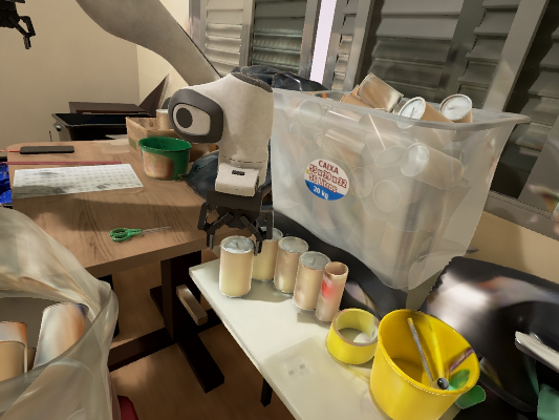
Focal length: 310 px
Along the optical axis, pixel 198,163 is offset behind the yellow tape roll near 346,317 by 0.414 metres.
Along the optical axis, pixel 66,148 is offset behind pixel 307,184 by 0.432 metres.
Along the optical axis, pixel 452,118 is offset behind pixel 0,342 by 0.195 metres.
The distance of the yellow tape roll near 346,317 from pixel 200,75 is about 0.552 metres.
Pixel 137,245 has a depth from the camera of 0.697 metres.
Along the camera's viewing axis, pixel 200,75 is 0.619 metres out.
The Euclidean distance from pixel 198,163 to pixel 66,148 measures 0.518 metres.
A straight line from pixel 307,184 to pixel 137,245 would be 0.396 metres long.
